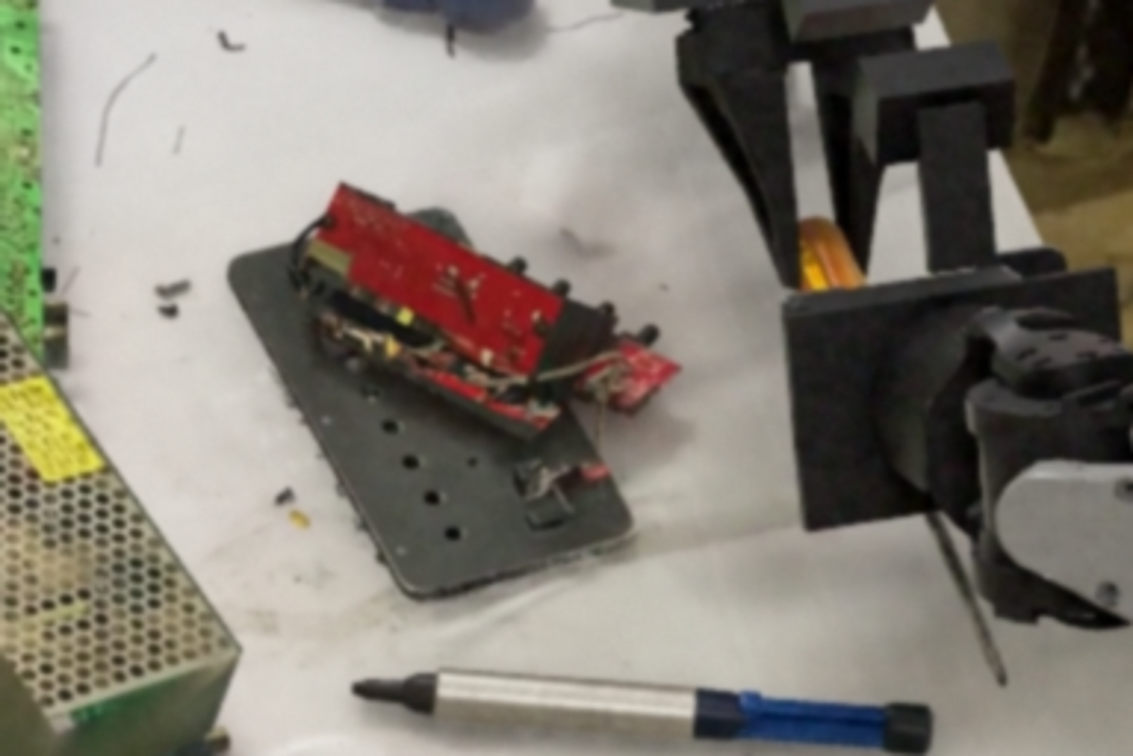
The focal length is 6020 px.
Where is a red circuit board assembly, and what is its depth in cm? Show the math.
Position in the image: (393, 273)
Edge pixels: (425, 388), (492, 258)
Apparent size = sqrt((492 - 425)^2 + (388 - 258)^2) = 146 px
True size: about 5.1 cm
Depth = focal length * true size / apparent size = 6020 * 5.1 / 146 = 210.3 cm
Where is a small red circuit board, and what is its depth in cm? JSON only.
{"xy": [635, 391], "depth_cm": 203.2}
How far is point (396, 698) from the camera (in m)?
1.94
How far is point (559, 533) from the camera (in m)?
2.00
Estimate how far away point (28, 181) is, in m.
2.06
